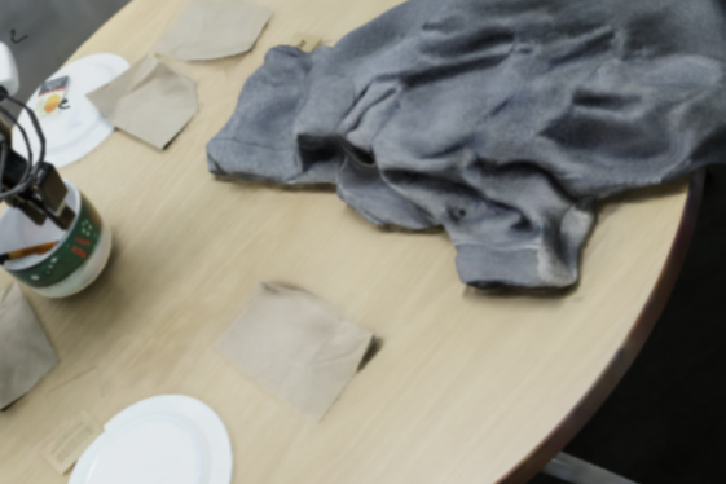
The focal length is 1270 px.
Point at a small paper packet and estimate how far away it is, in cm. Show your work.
Pixel: (66, 456)
Edges: (50, 464), (94, 420)
Span in pixels = √((94 − 50)² + (464 − 420)²) = 62 px
Physical span ≈ 6.1 cm
Depth = focal length × physical span / span in pixels = 1270 × 6.1 / 62 = 125.0 cm
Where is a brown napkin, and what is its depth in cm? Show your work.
Pixel: (282, 360)
Edges: (265, 388), (323, 300)
Span in pixels = √((323 − 265)² + (388 − 300)²) = 105 px
Physical span ≈ 10.1 cm
Depth = focal length × physical span / span in pixels = 1270 × 10.1 / 105 = 122.2 cm
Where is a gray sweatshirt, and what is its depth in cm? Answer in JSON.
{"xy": [454, 111], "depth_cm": 115.5}
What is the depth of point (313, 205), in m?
1.322
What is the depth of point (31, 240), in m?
1.463
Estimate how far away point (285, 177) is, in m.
1.344
